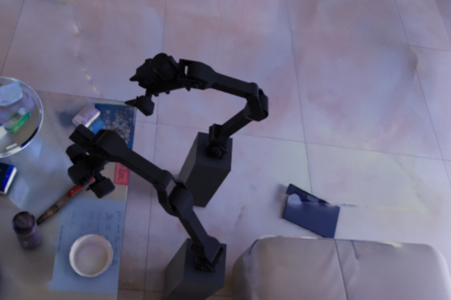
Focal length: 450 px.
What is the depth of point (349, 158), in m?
2.381
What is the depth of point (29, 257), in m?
1.388
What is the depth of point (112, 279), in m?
1.401
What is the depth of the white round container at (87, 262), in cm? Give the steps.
Real size ≈ 12.6 cm
Edges: (91, 233), (91, 276)
Size in pixels = 276 − 233 = 43 px
Depth = focal length × real size / size in pixels = 450 × 12.6 / 43 = 131.9 cm
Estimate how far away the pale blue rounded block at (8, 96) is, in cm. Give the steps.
Real size ≈ 7.2 cm
Edges: (3, 84), (12, 103)
Size in pixels = √((12 − 3)² + (103 − 84)²) = 21 px
Depth = focal length × real size / size in pixels = 450 × 7.2 / 21 = 154.3 cm
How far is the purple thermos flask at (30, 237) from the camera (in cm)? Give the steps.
Real size ≈ 6.4 cm
Edges: (19, 242), (39, 234)
Size in pixels = √((39 − 19)² + (242 − 234)²) = 22 px
Depth = focal length × real size / size in pixels = 450 × 6.4 / 22 = 130.9 cm
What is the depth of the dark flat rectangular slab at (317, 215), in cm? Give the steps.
Real size ≈ 26.1 cm
Edges: (286, 201), (336, 224)
Size in pixels = √((336 − 286)² + (224 − 201)²) = 55 px
Depth = focal length × real size / size in pixels = 450 × 26.1 / 55 = 213.5 cm
